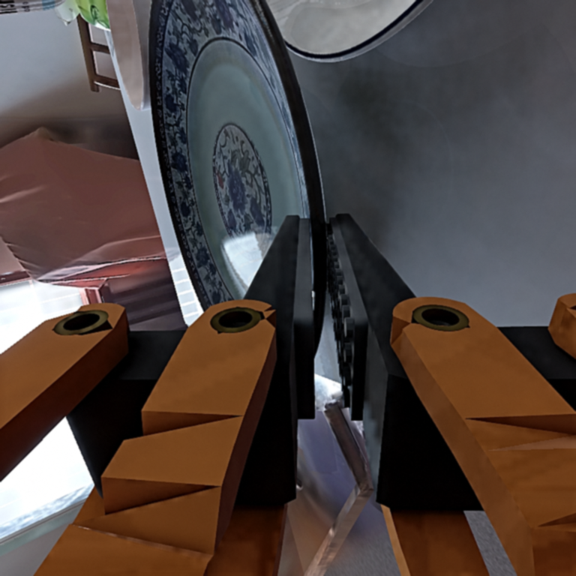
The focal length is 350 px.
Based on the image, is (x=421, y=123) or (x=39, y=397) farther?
(x=421, y=123)

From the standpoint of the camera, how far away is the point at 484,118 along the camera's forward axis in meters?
0.124

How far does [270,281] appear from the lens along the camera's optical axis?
0.204 ft

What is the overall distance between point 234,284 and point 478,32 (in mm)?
169

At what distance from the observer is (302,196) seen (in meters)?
0.121

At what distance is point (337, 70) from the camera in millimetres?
179

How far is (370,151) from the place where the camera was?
0.174 m

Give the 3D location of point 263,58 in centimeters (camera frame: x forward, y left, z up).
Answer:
(11.4, 0.8, 7.5)

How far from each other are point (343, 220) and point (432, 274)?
82mm

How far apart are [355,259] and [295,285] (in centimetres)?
1.5

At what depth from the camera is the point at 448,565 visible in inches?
1.61

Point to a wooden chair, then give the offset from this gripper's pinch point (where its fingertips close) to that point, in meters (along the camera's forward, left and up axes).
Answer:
[91,58], offset (1.190, 0.746, 0.845)

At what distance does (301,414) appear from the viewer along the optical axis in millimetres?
59

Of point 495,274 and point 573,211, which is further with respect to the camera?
point 495,274

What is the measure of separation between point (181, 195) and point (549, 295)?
0.220m

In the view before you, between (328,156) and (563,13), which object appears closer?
(563,13)

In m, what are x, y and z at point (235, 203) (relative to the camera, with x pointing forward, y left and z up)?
(0.190, 0.029, 0.046)

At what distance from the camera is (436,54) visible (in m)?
0.133
